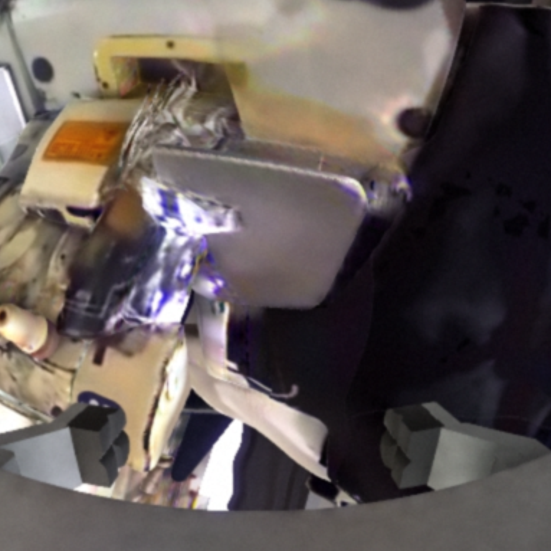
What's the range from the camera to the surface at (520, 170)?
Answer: The depth is 20.7 cm.
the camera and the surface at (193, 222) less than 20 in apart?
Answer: Yes.
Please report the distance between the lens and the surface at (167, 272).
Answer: 21.5 cm, roughly.
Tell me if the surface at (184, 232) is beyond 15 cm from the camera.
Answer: Yes.
